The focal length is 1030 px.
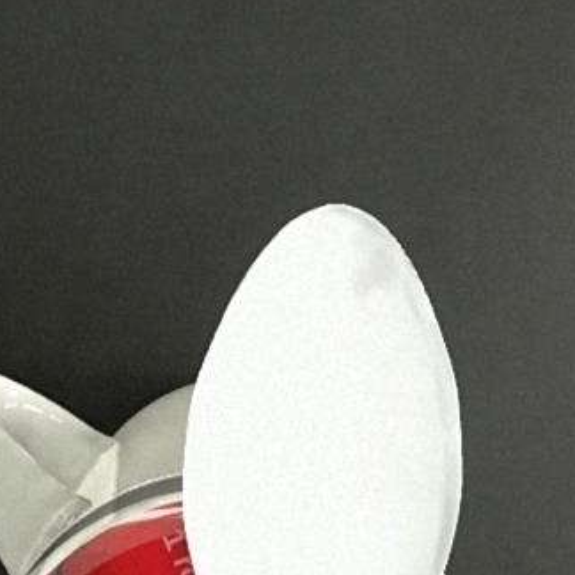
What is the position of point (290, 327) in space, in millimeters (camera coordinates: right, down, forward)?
(0, 4, 112)

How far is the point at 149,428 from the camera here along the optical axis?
0.690 feet

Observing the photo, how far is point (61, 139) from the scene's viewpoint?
0.27m

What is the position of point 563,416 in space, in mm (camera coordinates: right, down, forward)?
(73, 34, 273)

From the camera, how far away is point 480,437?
0.893 ft

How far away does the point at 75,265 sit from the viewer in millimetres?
269

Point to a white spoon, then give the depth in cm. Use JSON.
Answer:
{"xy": [373, 421], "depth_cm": 11.7}

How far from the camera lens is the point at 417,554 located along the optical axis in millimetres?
115

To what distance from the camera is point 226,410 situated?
11.1cm

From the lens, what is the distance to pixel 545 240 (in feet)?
0.90

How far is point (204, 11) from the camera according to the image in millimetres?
273
